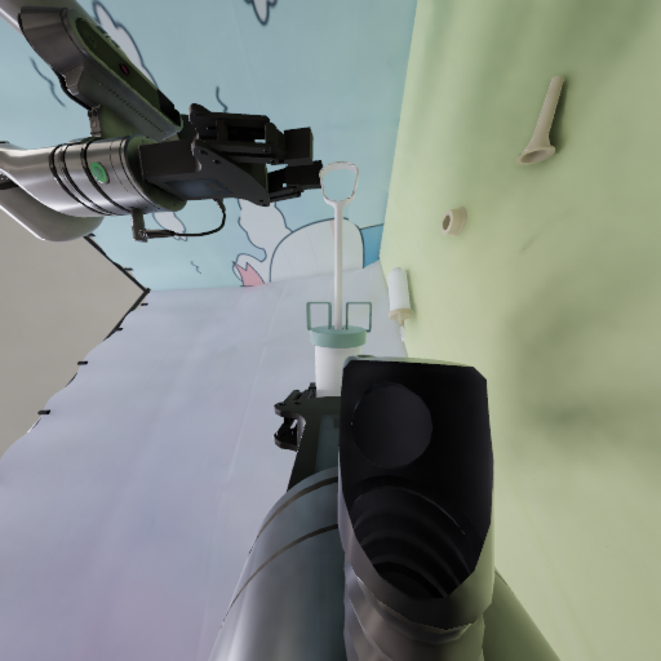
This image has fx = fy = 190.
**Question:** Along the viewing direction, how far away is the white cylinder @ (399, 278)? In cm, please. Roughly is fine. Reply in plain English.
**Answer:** The white cylinder @ (399, 278) lies at roughly 44 cm from the camera.

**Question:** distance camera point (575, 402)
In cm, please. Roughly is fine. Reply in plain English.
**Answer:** Relative to the camera, point (575, 402) sits at a depth of 14 cm.

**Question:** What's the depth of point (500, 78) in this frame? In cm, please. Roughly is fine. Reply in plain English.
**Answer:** The camera sees point (500, 78) at a depth of 19 cm.

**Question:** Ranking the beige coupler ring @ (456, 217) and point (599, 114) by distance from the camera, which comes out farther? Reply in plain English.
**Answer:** Of the two, the beige coupler ring @ (456, 217) and point (599, 114), the farther is the beige coupler ring @ (456, 217).

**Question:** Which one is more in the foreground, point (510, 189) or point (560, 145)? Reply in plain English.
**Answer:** Measured from the camera, the closer of point (510, 189) and point (560, 145) is point (560, 145).

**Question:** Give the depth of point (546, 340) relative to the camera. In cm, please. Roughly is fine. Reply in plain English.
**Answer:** The range from the camera to point (546, 340) is 16 cm.

